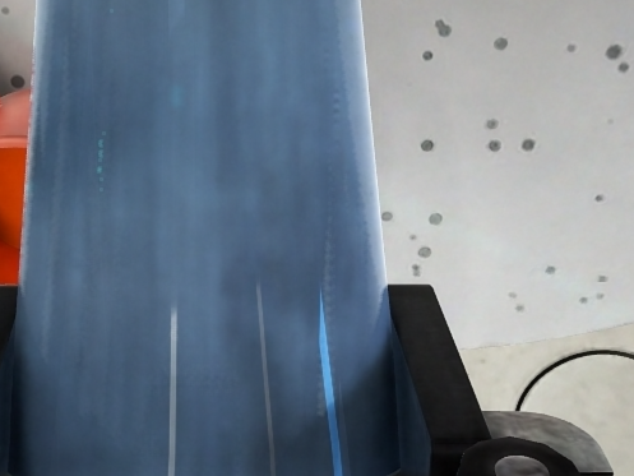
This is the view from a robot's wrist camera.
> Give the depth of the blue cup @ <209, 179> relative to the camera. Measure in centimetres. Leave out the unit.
11.2
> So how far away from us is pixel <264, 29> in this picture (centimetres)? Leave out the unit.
11.5
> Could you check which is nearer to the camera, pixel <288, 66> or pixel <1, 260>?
pixel <288, 66>
